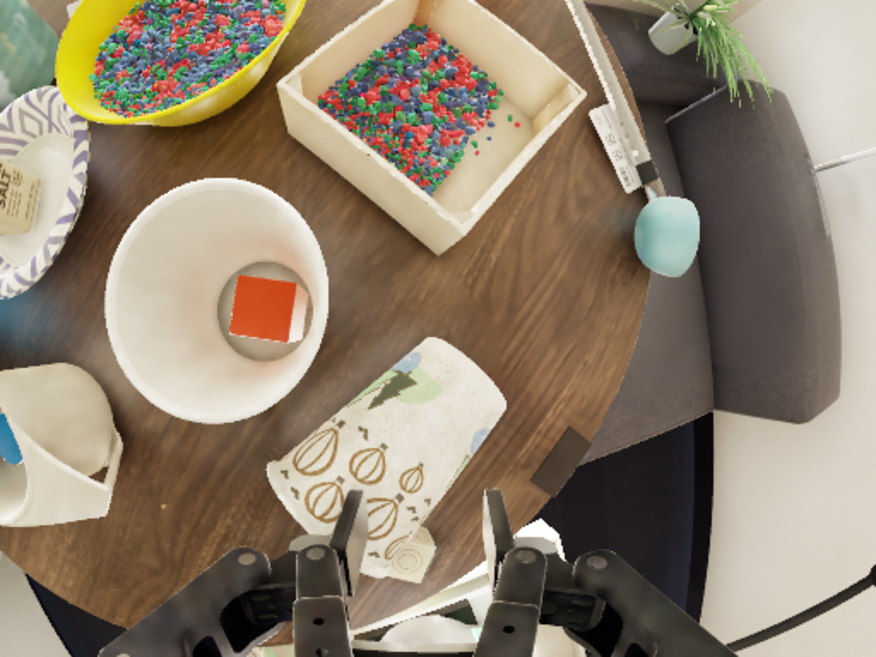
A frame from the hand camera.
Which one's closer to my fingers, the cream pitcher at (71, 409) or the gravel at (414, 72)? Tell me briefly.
The cream pitcher is nearer.
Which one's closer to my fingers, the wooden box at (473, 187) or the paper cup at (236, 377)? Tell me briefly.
The paper cup is nearer.
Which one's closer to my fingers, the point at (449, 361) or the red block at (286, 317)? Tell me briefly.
The point at (449, 361) is nearer.
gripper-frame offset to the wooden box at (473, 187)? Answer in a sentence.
Move the gripper 2.8 centimeters to the right, 14.2 centimeters up and 14.0 centimeters forward.
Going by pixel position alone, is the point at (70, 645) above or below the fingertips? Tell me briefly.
The point at (70, 645) appears below the fingertips in the picture.
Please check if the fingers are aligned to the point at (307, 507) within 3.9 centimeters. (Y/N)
N.
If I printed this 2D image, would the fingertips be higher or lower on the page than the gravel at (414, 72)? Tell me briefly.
In the 2D image, the fingertips appear lower than the gravel at (414, 72).
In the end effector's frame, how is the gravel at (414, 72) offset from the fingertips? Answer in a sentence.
It's 1.1 centimeters to the left, 22.6 centimeters up and 13.7 centimeters forward.
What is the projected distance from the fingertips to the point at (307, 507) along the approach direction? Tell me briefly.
Approx. 2.2 centimeters.
